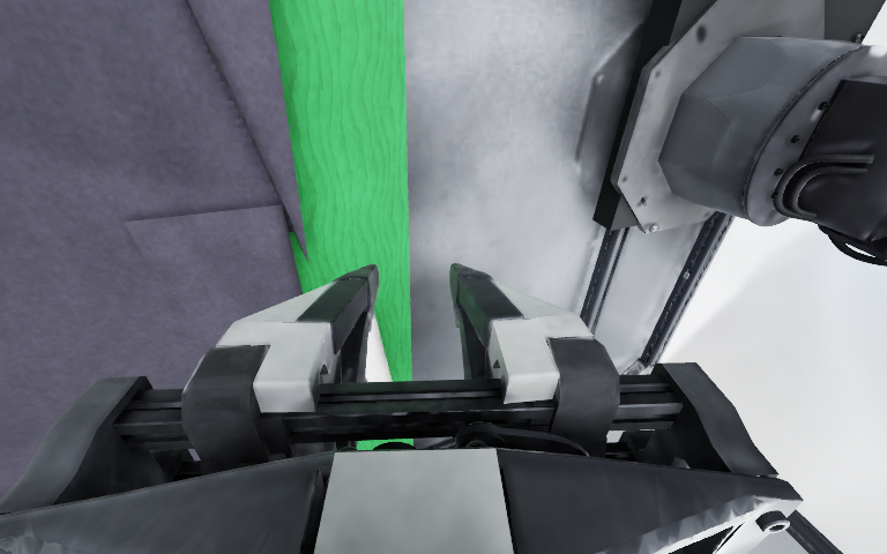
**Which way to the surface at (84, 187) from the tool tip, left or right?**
Horizontally, the surface at (84, 187) is offset from the gripper to the left.

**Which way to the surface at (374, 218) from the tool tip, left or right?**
Horizontally, the surface at (374, 218) is offset from the gripper to the left.

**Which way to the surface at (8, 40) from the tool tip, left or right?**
Horizontally, the surface at (8, 40) is offset from the gripper to the left.

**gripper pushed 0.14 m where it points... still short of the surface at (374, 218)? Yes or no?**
no

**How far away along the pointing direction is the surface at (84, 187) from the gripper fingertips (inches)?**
Along where the gripper points, the separation between its tips and the surface at (84, 187) is 0.6 in.

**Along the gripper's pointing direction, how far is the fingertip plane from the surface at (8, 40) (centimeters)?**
Moving straight along its axis, the tool tip reaches the level of the surface at (8, 40) after 1.4 cm.

